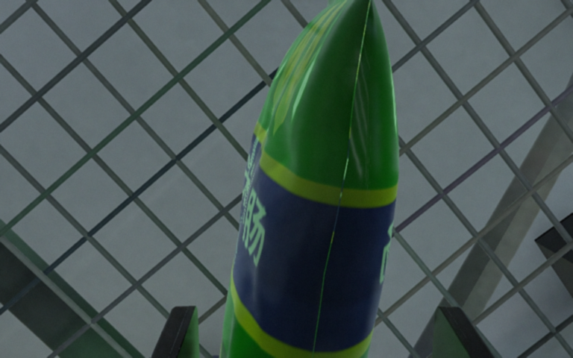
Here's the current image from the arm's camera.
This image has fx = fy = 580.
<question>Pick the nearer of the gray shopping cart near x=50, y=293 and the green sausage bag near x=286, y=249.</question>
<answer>The nearer one is the green sausage bag.</answer>
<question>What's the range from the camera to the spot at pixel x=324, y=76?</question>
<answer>It's about 125 millimetres away.</answer>
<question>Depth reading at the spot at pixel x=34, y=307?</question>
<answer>Somewhere near 267 millimetres.</answer>
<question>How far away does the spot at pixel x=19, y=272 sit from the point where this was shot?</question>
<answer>Around 263 millimetres.</answer>
